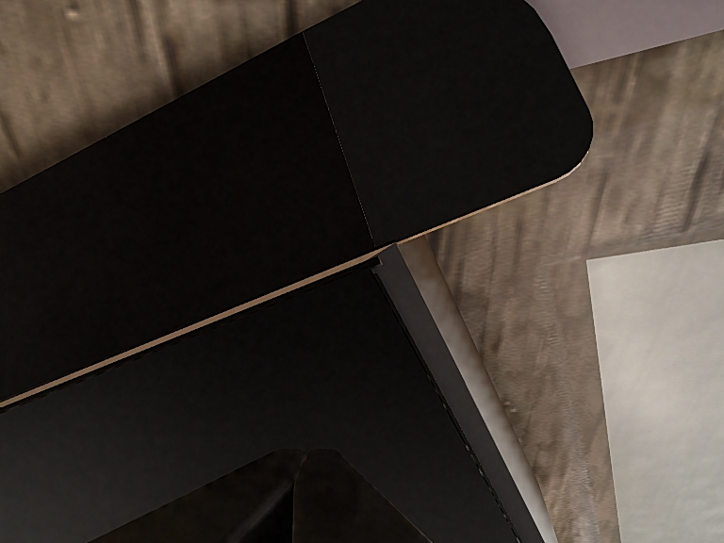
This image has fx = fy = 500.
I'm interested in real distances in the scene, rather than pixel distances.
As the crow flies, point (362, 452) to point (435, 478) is 0.020 meters.
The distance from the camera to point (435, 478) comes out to 0.118 meters.
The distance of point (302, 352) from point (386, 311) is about 0.019 meters.
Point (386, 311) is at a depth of 0.092 meters.
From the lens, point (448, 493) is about 0.121 meters away.
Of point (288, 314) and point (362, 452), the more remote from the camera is point (362, 452).
